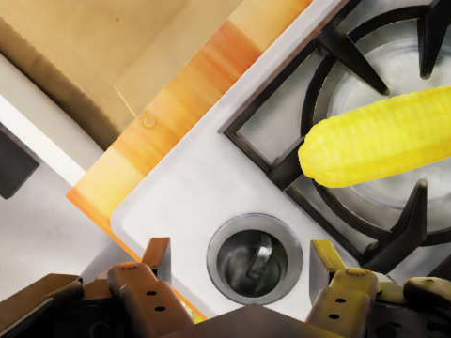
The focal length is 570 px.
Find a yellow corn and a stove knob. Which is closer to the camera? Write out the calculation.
Yellow corn: pixel (446, 131), depth ≈ 23.4 cm
Stove knob: pixel (252, 264), depth ≈ 27.2 cm
Comparison: 23.4 < 27.2
Closer: yellow corn
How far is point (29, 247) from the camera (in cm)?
88.7
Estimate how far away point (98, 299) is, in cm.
15.0
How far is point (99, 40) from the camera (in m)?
0.38
